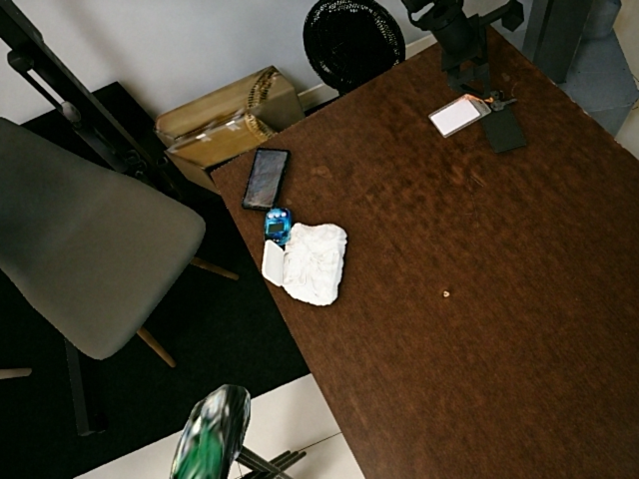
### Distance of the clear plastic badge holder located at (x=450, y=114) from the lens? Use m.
1.04 meters.

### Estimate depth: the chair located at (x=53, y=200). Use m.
1.46 meters.

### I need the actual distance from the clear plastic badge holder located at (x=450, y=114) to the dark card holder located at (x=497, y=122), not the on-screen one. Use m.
0.10 meters.

